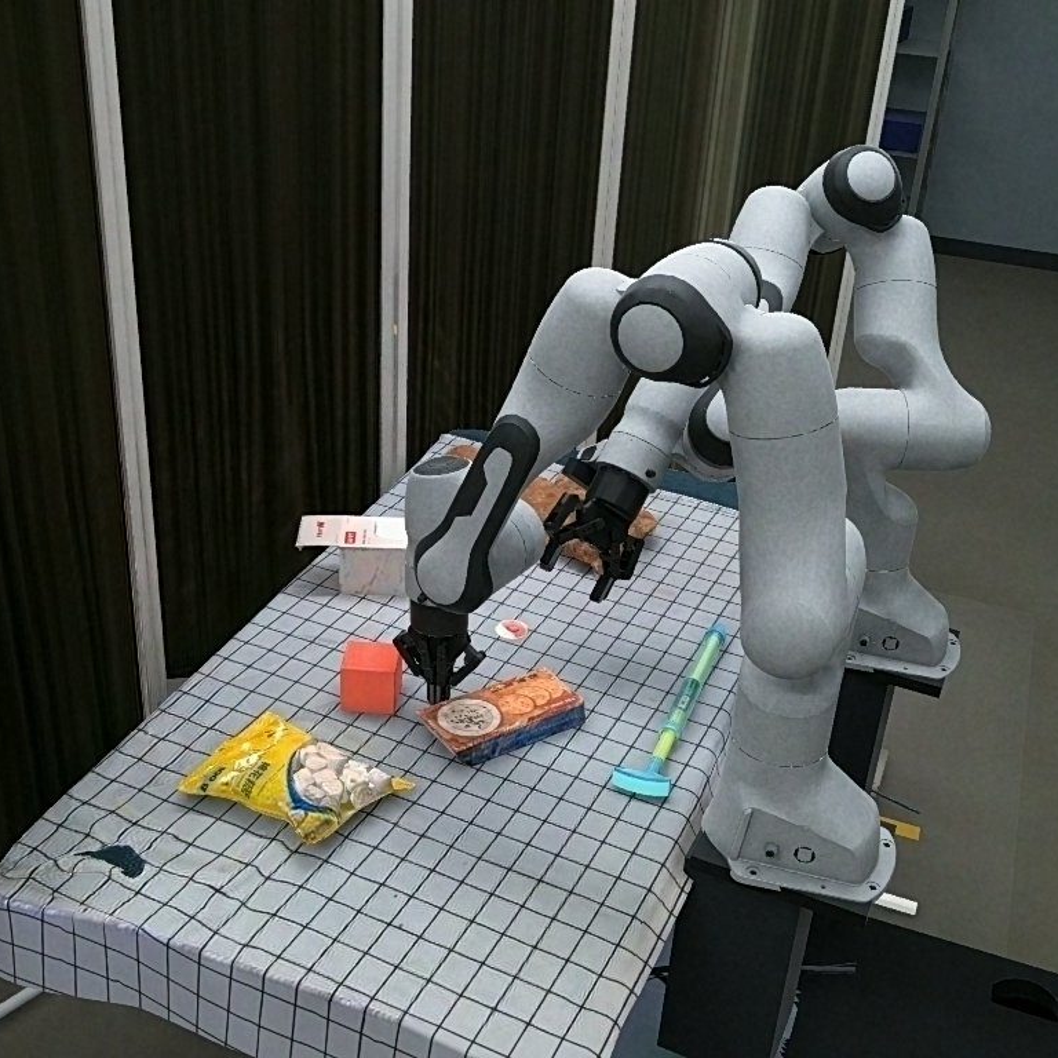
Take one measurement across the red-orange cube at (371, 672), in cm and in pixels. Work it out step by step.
True size ≈ 9.3 cm
Opposite edges: (369, 712), (373, 642)
Size in pixels = √((373 − 369)² + (712 − 642)²) = 70 px
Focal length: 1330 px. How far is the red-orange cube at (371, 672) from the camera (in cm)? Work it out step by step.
Distance from the camera = focal length × true size ÷ size in pixels = 1330 × 9.3 ÷ 70 = 176.7 cm
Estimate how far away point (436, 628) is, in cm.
165.3
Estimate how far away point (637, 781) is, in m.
1.62
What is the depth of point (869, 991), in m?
2.11
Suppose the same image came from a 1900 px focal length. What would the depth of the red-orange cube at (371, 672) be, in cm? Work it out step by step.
Distance from the camera = focal length × true size ÷ size in pixels = 1900 × 9.3 ÷ 70 = 252.4 cm
